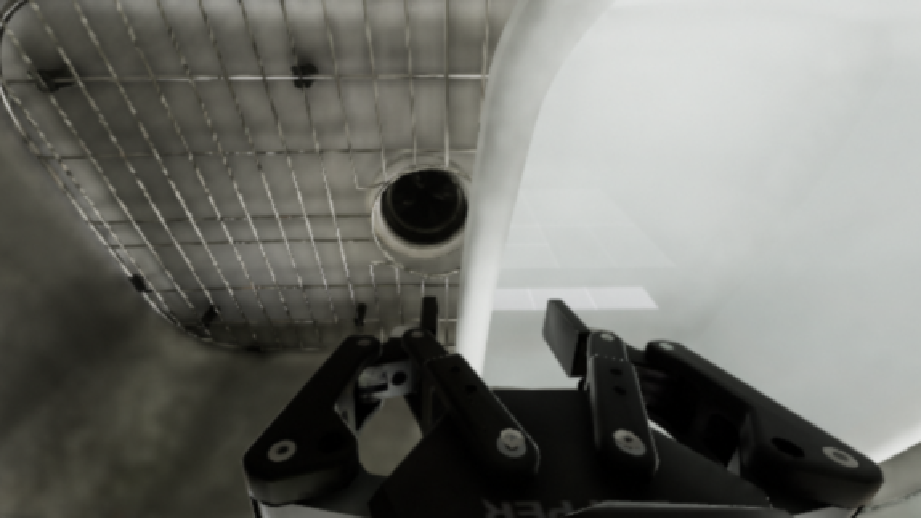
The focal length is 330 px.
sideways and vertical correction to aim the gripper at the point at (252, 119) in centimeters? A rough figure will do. Left by 18 cm / up by 11 cm
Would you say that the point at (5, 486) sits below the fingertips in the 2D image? Yes
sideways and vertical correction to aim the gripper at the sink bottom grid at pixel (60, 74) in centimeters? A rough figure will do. Left by 31 cm / up by 13 cm
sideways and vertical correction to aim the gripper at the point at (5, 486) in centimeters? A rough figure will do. Left by 38 cm / down by 18 cm
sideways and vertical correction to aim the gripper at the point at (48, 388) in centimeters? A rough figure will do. Left by 39 cm / down by 12 cm
